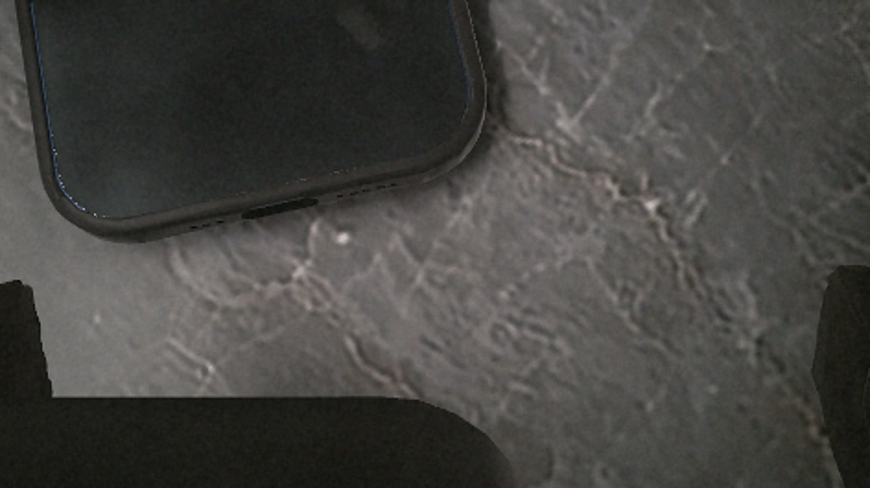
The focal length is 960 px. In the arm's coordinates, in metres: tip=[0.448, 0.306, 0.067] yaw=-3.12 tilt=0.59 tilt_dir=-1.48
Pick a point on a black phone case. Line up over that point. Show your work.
Black phone case: at (177, 225)
Going straight down, the gripper lands at: (425, 379)
Gap right in the picture ~ -0.039 m
Gap up in the picture ~ 0.025 m
Picture right, in the arm's axes = (cos(yaw), sin(yaw)) = (cos(-3.12), sin(-3.12)) = (-1.000, -0.022)
Picture up, in the arm's axes = (-sin(yaw), cos(yaw)) = (0.022, -1.000)
Move = gap right * picture right + gap up * picture up = -0.039 * (-1.000, -0.022) + 0.025 * (0.022, -1.000) = (0.040, -0.024) m
Target = tip + move = (0.448, 0.306) + (0.040, -0.024) = (0.488, 0.282) m
Distance to move = sqrt(0.040**2 + (-0.024)**2) = 0.047 m
Already lined up (within 0.02 m)? 0.047 >= 0.02, so no
